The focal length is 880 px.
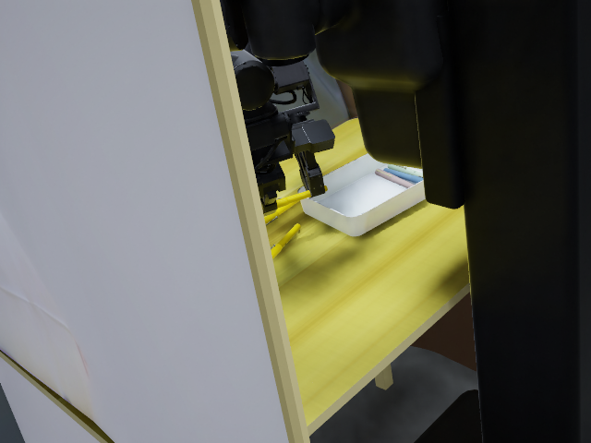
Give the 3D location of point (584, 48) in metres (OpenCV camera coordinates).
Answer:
(0.349, -0.209, 1.063)

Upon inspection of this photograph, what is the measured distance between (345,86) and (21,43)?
49.93 inches

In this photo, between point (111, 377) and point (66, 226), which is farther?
point (111, 377)

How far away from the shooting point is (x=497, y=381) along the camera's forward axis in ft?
4.605

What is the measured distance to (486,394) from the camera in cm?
143.7

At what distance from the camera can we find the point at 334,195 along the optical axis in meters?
1.781

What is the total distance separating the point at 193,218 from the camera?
760mm

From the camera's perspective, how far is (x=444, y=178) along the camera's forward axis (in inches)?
49.17

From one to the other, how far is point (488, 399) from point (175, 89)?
94.3 centimetres

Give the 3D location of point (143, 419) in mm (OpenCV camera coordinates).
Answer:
(-191, 249, 1111)

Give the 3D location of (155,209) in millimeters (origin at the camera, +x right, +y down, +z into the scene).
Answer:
(-128, -11, 810)

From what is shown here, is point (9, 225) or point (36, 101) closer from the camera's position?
point (36, 101)

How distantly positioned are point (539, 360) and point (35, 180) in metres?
0.771

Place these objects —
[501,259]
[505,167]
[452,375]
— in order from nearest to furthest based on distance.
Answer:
[505,167], [501,259], [452,375]

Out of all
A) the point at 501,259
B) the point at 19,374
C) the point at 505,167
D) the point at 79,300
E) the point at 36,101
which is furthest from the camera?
the point at 19,374

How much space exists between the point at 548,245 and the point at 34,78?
2.316 feet

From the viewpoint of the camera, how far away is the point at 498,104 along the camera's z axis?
115.1cm

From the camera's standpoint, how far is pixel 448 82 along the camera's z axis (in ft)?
3.847

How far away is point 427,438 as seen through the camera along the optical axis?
73.95 inches

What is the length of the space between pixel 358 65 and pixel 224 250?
1.803ft

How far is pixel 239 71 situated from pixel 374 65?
237 mm

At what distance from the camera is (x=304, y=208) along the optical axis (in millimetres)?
1726

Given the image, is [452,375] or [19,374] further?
[452,375]
